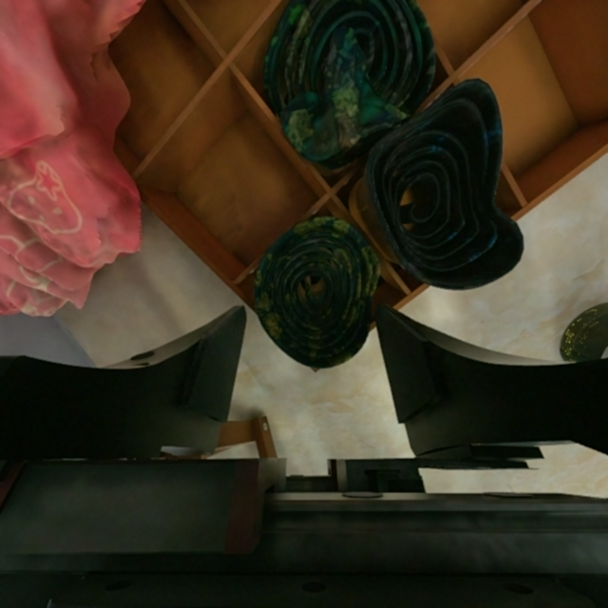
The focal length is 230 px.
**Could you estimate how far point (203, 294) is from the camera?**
8.3 inches.

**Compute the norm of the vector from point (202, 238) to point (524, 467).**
7.5 inches.

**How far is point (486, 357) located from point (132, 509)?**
3.3 inches.

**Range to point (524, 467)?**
2.6 inches.

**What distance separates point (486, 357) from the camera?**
2.7 inches.

